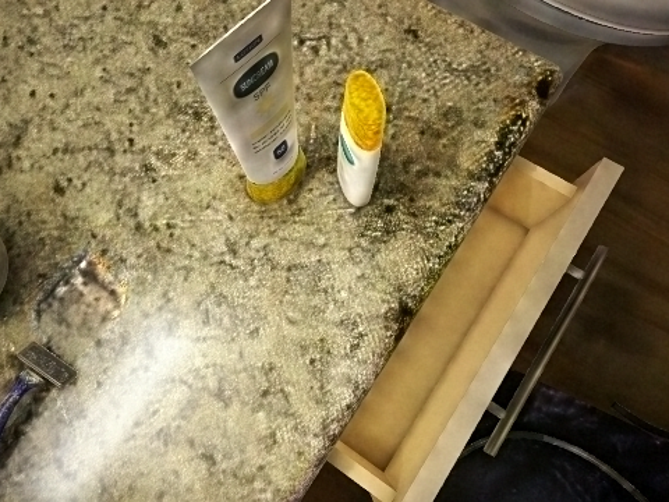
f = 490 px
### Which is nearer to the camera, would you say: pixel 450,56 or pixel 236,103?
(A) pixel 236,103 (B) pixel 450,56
A

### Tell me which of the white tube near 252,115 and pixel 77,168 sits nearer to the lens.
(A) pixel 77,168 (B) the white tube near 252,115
B

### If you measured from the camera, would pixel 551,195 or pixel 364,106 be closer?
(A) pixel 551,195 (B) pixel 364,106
B

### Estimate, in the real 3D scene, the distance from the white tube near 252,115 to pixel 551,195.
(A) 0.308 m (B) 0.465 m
A

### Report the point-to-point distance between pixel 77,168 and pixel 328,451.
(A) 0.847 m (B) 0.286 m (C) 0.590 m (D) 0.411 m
B

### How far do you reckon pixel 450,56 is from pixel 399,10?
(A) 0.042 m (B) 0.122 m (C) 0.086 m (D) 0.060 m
D

